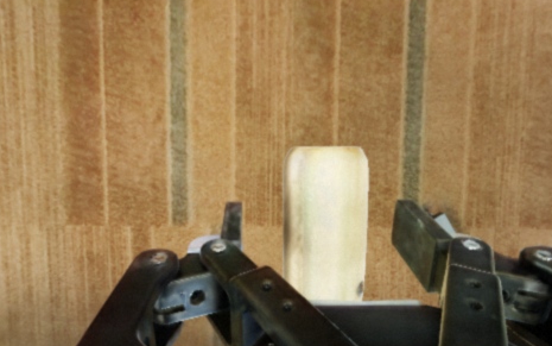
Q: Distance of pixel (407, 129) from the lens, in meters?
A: 1.000 meters
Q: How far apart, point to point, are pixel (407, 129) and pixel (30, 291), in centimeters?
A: 110.6 centimeters
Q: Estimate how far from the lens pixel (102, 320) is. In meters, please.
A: 0.085 meters
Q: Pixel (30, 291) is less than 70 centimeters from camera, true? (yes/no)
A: no
